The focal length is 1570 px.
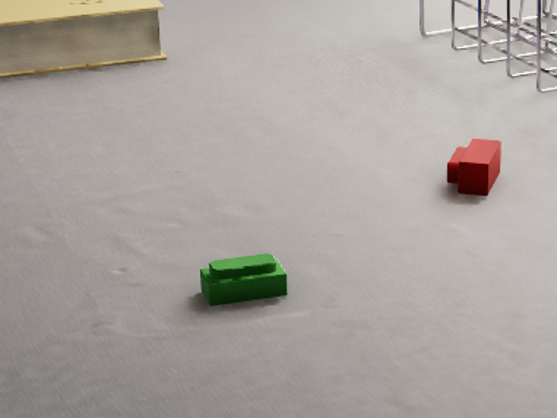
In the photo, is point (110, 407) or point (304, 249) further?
point (304, 249)

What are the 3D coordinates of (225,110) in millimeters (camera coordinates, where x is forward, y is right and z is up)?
(788, -26, 49)

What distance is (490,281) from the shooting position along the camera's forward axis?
59.3 cm

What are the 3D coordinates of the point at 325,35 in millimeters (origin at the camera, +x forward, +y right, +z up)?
(908, 27, 100)

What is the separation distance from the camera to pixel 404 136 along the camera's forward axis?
0.745 metres

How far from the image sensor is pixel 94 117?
2.569ft

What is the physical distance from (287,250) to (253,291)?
47mm

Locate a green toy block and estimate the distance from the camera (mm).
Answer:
[272,278], 582 mm

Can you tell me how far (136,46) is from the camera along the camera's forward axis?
86.7 centimetres

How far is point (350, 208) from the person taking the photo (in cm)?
66.4

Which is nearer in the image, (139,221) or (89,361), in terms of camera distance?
(89,361)

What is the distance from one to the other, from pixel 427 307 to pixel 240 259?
0.072 metres

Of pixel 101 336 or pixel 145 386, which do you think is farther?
pixel 101 336

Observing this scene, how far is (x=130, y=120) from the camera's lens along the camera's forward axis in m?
0.777

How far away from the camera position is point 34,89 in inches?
32.57

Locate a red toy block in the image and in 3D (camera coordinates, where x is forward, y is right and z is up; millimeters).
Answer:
(478, 177), at (670, 86, 13)

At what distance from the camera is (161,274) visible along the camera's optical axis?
60.8 cm

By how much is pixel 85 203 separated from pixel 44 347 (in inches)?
5.26

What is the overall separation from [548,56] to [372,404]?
39.8 cm
